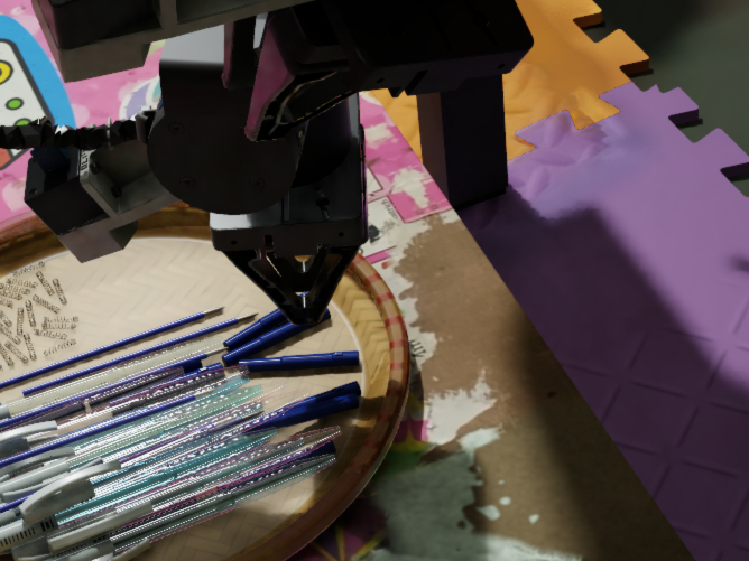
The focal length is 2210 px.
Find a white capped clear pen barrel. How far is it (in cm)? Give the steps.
Position in the image: (34, 511)
Edge pixels: (20, 513), (308, 387)
Size in pixels = √((308 - 20)² + (513 - 387)²) = 314 px
Actual size ≈ 14.3 cm
Depth = focal length × actual size / size in pixels = 2210 × 14.3 / 314 = 100.6 cm
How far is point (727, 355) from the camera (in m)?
1.398
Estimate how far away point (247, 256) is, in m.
0.967
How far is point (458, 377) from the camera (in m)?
1.032
